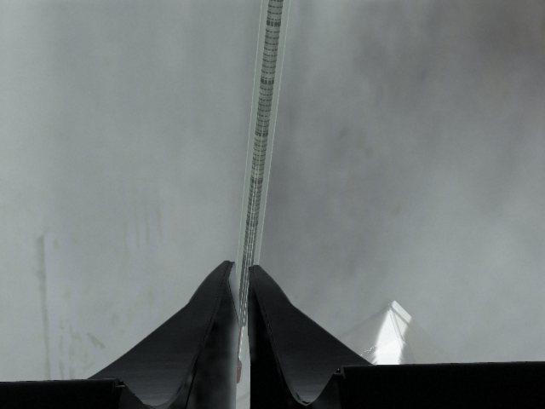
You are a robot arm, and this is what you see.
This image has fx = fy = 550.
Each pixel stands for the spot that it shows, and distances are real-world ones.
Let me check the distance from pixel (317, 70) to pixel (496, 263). approximately 100 mm
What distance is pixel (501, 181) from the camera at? approximately 183 mm
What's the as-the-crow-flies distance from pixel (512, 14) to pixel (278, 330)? approximately 114 mm
